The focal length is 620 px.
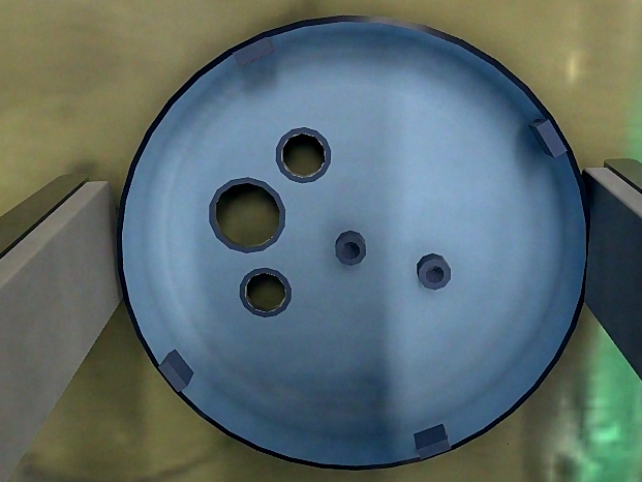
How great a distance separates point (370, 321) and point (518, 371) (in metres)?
0.023

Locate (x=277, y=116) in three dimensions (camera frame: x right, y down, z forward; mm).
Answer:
(-6, -18, 90)

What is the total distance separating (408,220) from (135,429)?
6.5 centimetres

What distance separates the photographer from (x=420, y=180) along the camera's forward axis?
0.092m

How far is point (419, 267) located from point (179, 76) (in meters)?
0.048

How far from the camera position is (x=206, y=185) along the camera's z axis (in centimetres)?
9.4

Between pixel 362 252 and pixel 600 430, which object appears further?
pixel 600 430

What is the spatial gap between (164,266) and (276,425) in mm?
31

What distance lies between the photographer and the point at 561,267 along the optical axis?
0.301ft

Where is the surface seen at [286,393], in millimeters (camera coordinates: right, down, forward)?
(-6, 25, 103)

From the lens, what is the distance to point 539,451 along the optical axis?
0.378ft

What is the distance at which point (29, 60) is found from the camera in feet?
0.322

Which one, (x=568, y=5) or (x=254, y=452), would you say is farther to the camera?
(x=254, y=452)

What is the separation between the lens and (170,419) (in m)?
0.115

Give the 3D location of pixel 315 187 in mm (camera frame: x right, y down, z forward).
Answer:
(-1, -8, 93)

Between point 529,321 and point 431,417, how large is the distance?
22 millimetres

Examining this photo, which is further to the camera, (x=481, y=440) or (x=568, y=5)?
(x=481, y=440)

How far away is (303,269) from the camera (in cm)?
9.7

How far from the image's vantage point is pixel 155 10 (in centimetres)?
9.5

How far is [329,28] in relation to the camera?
8.1 cm

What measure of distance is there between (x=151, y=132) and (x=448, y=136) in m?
0.042
